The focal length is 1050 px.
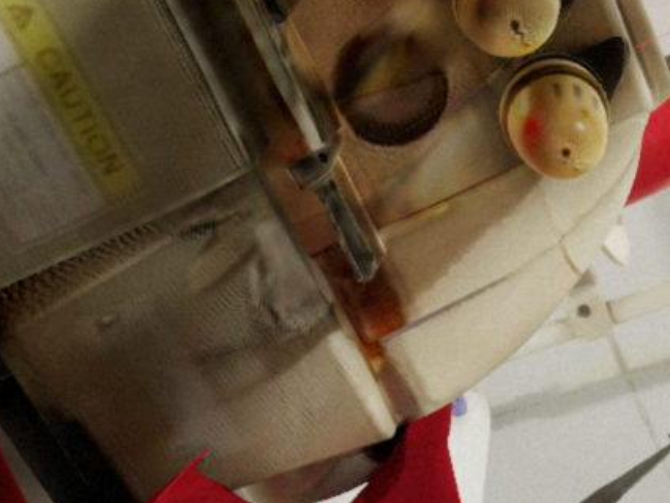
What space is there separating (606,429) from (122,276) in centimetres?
69.9

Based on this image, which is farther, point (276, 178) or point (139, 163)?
point (276, 178)

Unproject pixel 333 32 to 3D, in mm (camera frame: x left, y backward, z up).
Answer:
(0, -261, 55)

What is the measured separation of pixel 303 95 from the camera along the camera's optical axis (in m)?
0.242

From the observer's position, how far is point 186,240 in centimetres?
28.3

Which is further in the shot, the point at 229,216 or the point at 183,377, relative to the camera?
the point at 183,377

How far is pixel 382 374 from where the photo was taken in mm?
303

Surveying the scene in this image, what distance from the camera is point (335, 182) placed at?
0.263 meters

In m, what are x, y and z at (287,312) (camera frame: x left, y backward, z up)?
(0.013, -0.287, -0.017)

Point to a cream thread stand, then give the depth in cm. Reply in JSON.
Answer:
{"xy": [585, 306], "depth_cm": 64.5}

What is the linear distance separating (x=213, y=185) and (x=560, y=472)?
74.6 centimetres

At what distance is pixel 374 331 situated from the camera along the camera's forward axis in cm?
28.9

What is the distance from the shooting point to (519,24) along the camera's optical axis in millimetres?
212

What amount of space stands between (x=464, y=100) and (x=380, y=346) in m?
0.077

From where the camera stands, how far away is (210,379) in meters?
0.301

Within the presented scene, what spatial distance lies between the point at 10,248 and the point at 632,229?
63.8 centimetres

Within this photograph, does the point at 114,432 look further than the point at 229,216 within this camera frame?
Yes

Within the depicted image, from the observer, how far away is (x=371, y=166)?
273 millimetres
